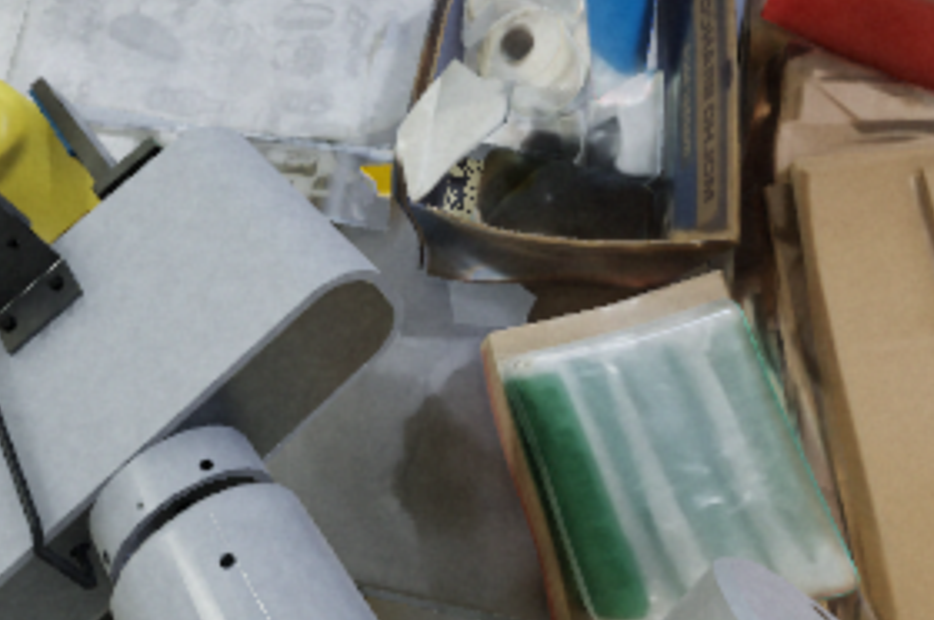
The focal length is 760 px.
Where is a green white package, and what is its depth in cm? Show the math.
Position in the image: (628, 481)
Edges: (557, 519), (793, 434)
Span in pixels = sqrt((793 - 557)^2 + (519 - 434)^2) = 251 px
Actual span ≈ 11.4 cm
Distance from the camera = focal length * actual span / span in pixels = 760 * 11.4 / 251 = 34.5 cm
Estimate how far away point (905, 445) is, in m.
0.374
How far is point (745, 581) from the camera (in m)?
0.124
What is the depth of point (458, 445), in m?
0.485
